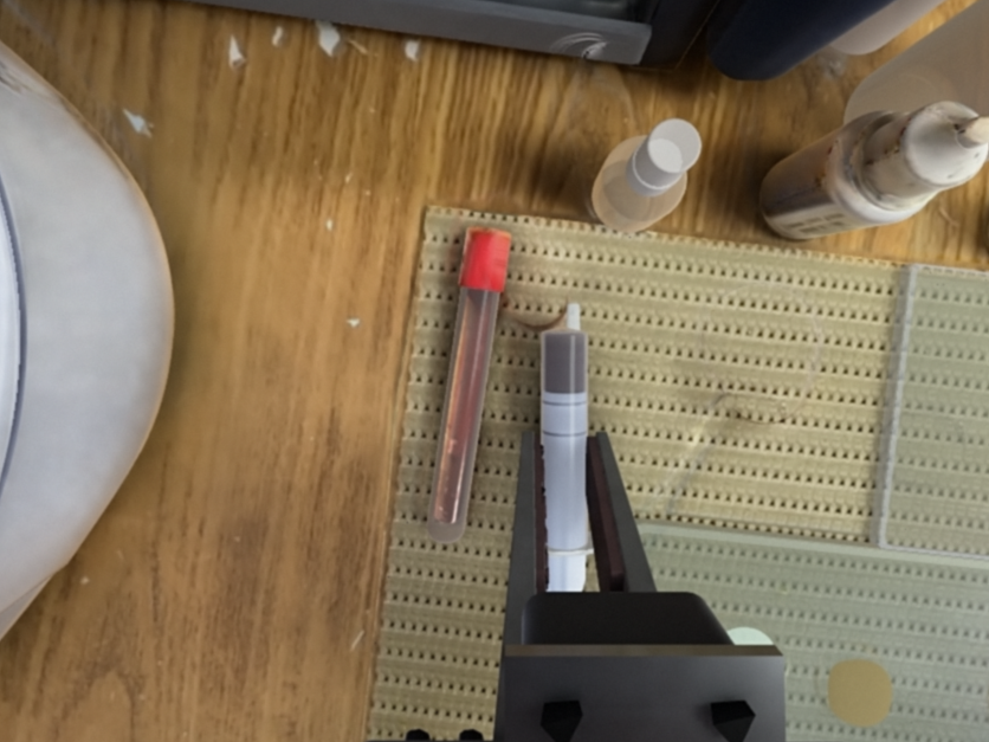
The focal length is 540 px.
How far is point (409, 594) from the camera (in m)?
0.194
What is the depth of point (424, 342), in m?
0.191
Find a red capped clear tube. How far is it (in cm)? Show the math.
Position in the image: (454, 427)
Edges: (443, 543), (480, 288)
Apparent size = √((480 - 443)² + (543 - 288)²) = 258 px
Actual size ≈ 8.4 cm
Distance from the camera = focal length · actual size / apparent size = 540 · 8.4 / 258 = 17.6 cm
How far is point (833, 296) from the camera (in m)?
0.190
